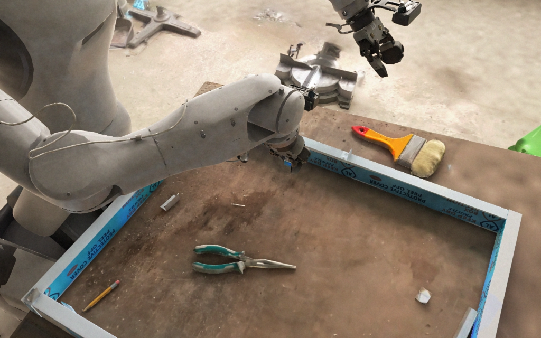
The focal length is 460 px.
the orange paint brush @ x=420, y=154 or the teal long nose pliers @ x=236, y=266 nearer camera: the teal long nose pliers
the surface at x=376, y=7 z distance from camera: 99.7 cm
the surface at x=516, y=234 observed depth: 88.9 cm
the surface at x=277, y=67 camera distance: 253.9 cm
camera range to the surface at x=22, y=138: 62.2 cm
the surface at x=106, y=64 observed depth: 98.9 cm
